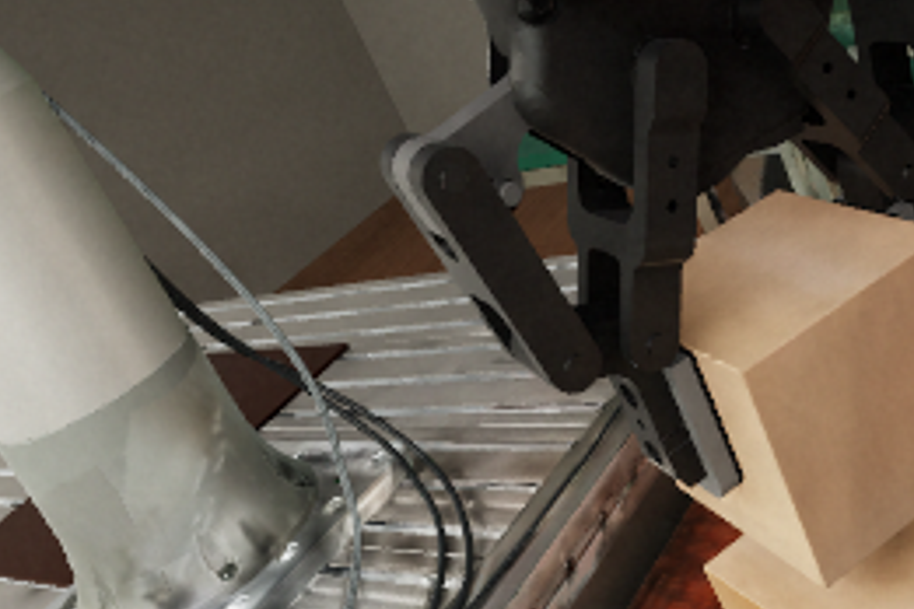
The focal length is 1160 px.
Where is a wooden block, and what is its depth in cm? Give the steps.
Position in the image: (863, 365)
Edge pixels: (839, 580), (847, 206)
Apparent size = √((847 − 839)² + (580 − 206)²) = 374 px
Real size ≈ 8.4 cm
Distance = focal length × real size ÷ apparent size = 1160 × 8.4 ÷ 374 = 26.1 cm
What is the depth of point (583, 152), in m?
0.231
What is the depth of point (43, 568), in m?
0.877
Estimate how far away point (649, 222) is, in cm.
23.0
